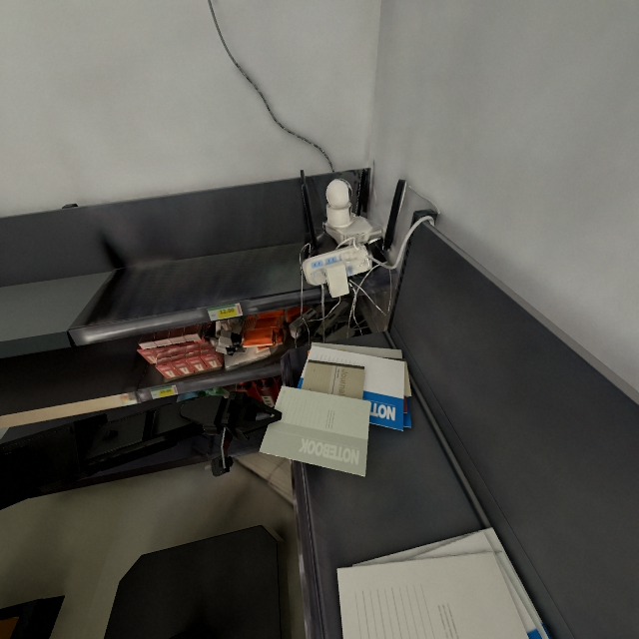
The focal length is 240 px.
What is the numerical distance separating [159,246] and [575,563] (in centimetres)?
110.6

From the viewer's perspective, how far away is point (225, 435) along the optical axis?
0.455m

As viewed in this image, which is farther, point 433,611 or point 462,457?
point 462,457

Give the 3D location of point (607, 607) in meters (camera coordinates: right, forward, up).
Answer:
(0.308, 0.253, -0.308)

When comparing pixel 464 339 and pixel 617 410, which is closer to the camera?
pixel 617 410

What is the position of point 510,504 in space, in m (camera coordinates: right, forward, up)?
(0.293, 0.362, -0.284)

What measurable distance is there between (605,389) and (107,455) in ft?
2.356

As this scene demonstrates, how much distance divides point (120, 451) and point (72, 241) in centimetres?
68.4

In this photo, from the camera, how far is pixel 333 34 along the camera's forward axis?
576mm

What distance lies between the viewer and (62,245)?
28.66 inches

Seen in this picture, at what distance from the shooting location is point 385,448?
19.90 inches

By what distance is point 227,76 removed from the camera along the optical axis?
59.1 centimetres

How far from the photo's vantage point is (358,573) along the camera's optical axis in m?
0.366

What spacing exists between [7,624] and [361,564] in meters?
1.500

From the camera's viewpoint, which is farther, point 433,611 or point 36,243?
point 36,243

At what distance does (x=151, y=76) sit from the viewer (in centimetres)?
56.8

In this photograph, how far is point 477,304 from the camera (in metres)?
0.353
